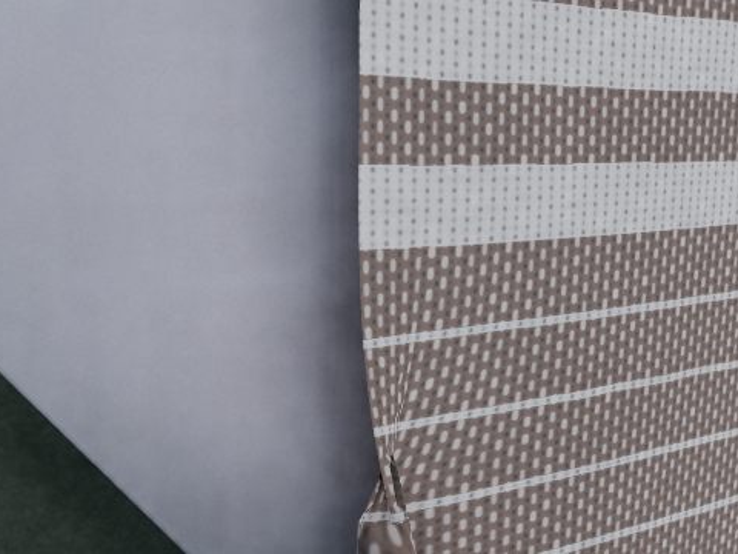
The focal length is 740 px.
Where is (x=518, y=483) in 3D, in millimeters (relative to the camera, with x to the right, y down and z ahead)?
(23, 32, 114)

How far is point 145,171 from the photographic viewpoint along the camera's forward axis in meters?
0.106

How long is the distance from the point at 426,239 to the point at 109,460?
5.8cm

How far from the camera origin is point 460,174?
0.334ft

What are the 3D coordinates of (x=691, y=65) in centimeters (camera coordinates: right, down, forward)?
(5.1, -3.3, 11.9)

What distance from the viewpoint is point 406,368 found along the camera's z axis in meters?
0.102

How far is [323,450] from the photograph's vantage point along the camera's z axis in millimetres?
121

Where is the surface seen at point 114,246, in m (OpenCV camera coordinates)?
(-0.037, -0.004, 0.106)

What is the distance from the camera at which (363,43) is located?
0.093m

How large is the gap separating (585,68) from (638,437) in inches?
2.40

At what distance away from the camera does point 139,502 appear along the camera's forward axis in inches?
4.44

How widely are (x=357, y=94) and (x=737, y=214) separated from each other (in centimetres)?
6.8

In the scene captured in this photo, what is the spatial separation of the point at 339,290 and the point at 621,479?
57 mm

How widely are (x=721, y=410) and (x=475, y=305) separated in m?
0.059

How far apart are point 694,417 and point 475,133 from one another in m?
0.067

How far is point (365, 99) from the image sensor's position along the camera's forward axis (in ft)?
0.307

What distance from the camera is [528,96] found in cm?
10.5

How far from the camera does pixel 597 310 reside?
0.117 metres
